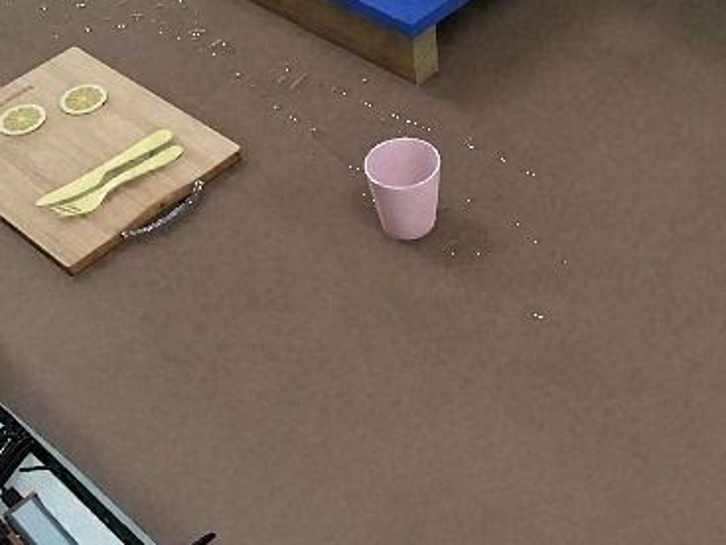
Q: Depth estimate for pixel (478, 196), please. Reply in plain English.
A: Pixel (478, 196) sits about 3.9ft away.
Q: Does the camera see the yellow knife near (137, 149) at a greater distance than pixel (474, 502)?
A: yes
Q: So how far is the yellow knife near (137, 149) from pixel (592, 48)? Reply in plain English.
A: That's roughly 1.9ft.
